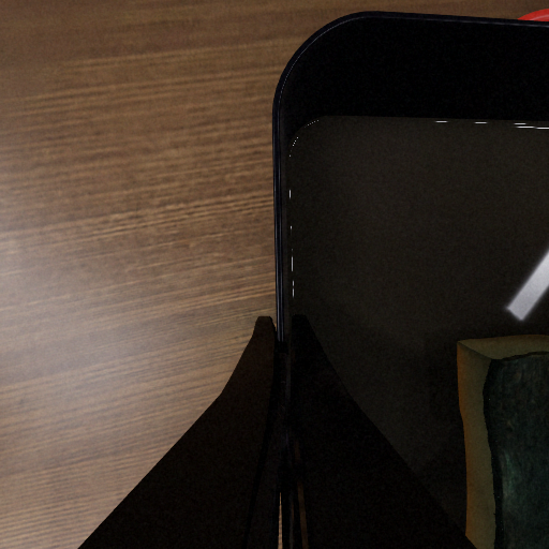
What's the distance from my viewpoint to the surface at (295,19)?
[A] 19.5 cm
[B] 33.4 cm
[A] 19.5 cm
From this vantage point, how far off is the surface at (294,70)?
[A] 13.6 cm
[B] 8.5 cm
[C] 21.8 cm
[B] 8.5 cm
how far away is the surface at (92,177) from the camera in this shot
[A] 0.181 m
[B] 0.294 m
[A] 0.181 m
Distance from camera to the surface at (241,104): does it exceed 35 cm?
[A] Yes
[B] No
[B] No
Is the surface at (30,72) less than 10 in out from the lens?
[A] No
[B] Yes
[B] Yes
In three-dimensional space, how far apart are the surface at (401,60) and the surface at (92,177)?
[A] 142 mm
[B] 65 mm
[A] 142 mm
